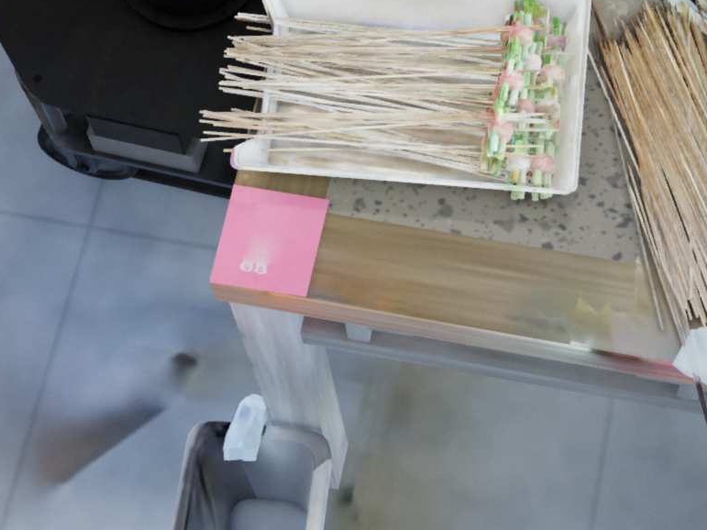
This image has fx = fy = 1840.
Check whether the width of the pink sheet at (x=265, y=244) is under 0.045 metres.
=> no
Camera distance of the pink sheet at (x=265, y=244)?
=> 1.89 metres
